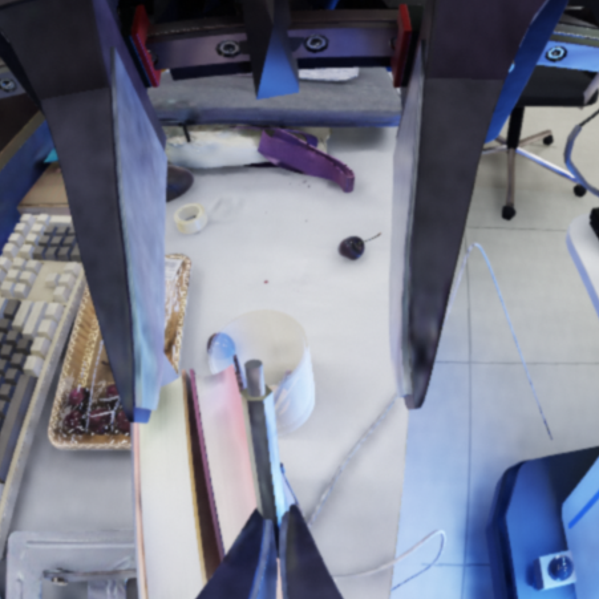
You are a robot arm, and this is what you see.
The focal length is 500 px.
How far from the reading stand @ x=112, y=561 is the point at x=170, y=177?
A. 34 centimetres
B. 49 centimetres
B. 49 centimetres
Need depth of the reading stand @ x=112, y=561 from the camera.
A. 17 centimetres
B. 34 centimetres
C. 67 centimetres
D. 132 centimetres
B. 34 centimetres
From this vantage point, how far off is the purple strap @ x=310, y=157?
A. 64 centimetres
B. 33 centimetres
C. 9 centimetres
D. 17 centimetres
A. 64 centimetres
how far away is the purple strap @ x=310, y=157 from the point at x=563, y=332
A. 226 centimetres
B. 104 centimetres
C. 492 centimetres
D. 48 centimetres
B. 104 centimetres
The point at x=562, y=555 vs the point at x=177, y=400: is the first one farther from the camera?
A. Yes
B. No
A. Yes
